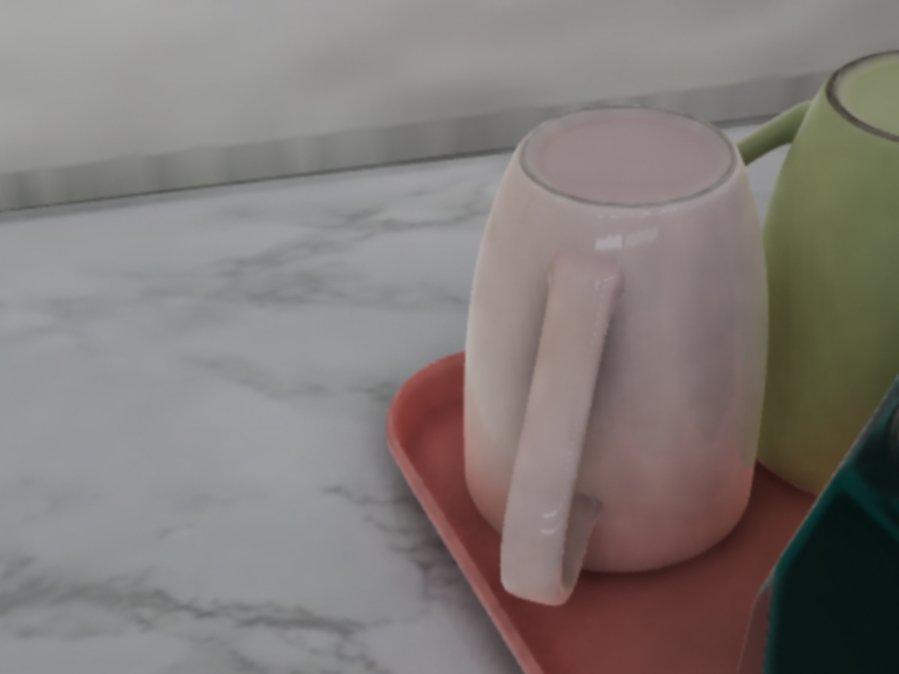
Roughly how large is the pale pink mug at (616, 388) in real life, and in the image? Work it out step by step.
True size ≈ 12.0 cm
Edge pixels: (616, 104), (616, 571)
Apparent size = 571 - 104 = 467 px
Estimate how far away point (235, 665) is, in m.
0.319
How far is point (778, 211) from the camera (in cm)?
32.7
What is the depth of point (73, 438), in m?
0.396
